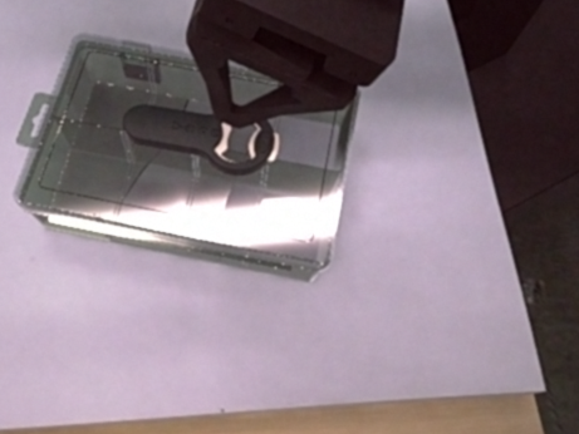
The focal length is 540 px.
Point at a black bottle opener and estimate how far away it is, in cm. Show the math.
Pixel: (197, 127)
Opposite edges: (124, 131), (278, 152)
Span in pixels = sqrt((278 - 124)**2 + (152 - 131)**2) = 155 px
Physical span ~ 9.6 cm
Depth = focal length * physical span / span in pixels = 540 * 9.6 / 155 = 33.4 cm
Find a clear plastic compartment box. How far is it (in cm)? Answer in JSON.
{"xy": [297, 238], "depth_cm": 32.0}
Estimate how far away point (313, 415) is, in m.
0.353
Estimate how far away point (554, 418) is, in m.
0.949
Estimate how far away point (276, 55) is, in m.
0.190
